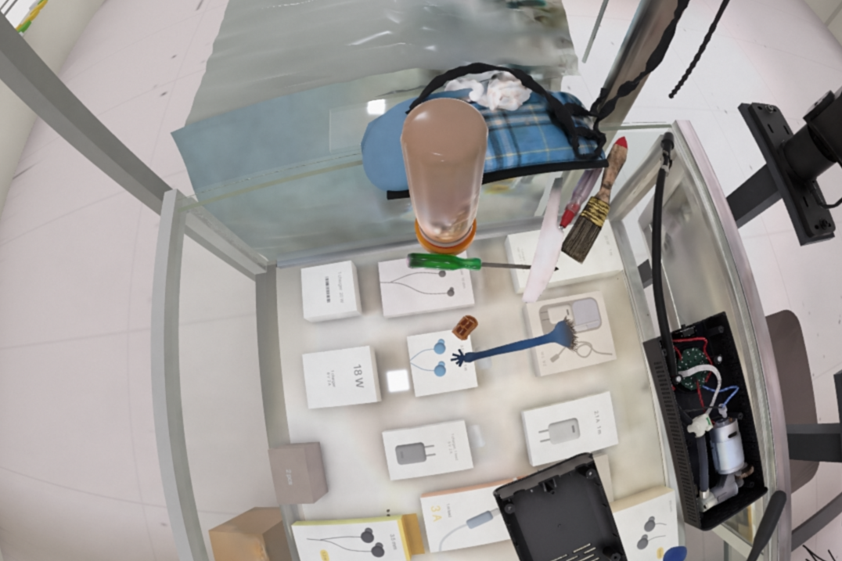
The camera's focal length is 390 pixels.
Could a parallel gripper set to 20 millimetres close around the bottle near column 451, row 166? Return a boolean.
false
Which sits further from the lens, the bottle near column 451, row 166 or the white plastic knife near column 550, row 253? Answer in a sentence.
It's the white plastic knife.
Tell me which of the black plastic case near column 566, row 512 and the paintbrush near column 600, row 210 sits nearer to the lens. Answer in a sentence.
The black plastic case is nearer the lens.
